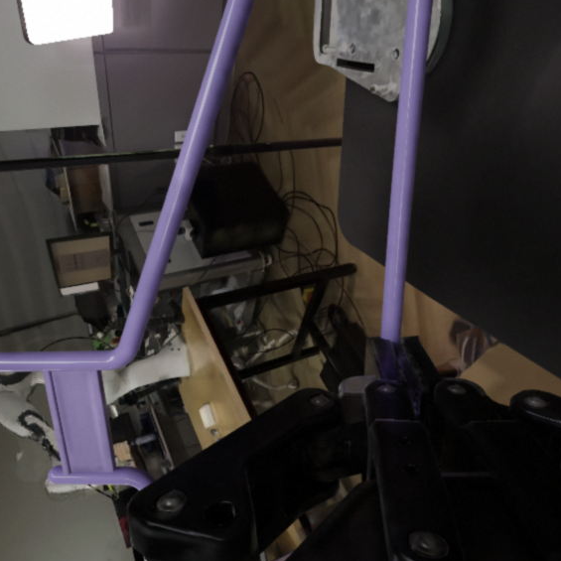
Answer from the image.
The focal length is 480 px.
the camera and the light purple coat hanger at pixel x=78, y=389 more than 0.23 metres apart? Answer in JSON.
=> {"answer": false}
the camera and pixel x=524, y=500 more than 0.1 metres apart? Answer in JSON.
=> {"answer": false}
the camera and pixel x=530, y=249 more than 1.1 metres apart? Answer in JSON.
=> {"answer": false}
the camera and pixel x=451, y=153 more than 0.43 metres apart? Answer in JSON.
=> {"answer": true}
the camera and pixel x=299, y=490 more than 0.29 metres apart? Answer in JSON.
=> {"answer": false}
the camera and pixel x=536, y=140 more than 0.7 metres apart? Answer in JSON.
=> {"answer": false}
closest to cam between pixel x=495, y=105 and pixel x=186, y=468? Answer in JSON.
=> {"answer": "pixel x=186, y=468"}
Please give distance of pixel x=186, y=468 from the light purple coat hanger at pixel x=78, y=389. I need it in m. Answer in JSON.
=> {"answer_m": 0.091}
